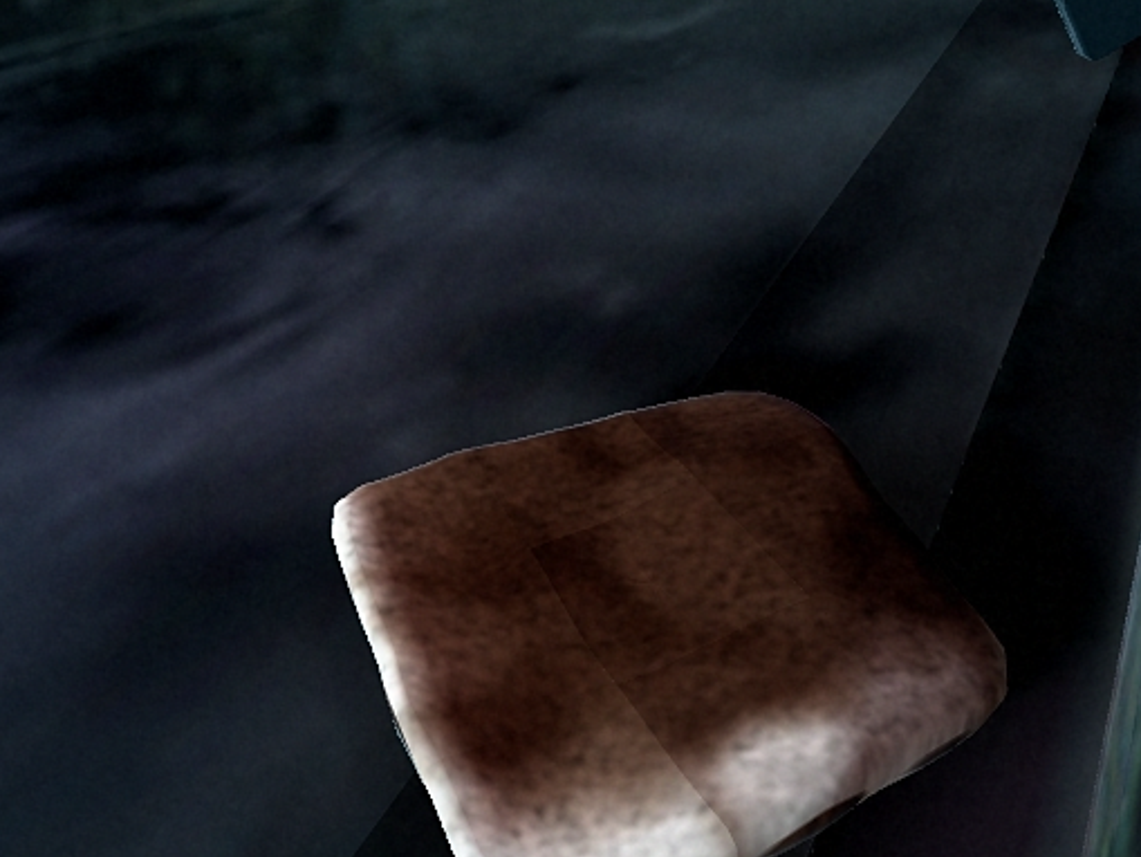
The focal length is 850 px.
width across the brown cream slab located at (704, 674) (centimeters) = 8.7
the brown cream slab located at (704, 674) depth (centimeters) = 12.3
